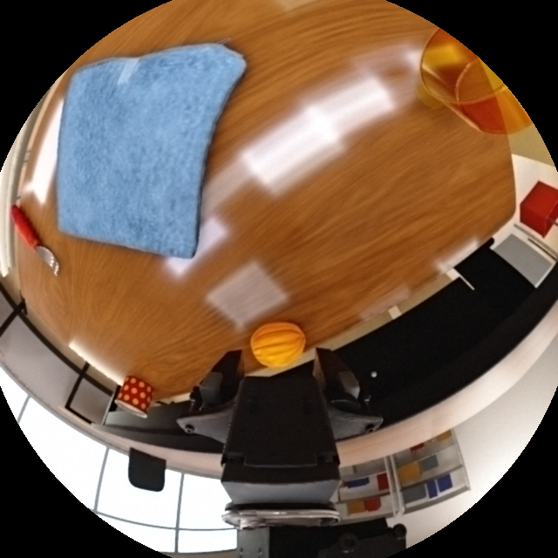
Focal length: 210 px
* **the red fork sideways correction (cm):** 27.2 to the left
* **remaining TCP advance to the point at (391, 207) (cm):** 0.9
* **forward gripper travel left to the red fork (cm):** 0.9
* **the point at (391, 207) left/right of gripper:** right
* **the point at (326, 225) distance (gripper tips) (cm):** 10.1
* **fingertip line-up move for the point at (188, 283) (cm):** 7.6 to the left, 4.9 up
* **the point at (188, 283) observed depth (cm):** 16.2
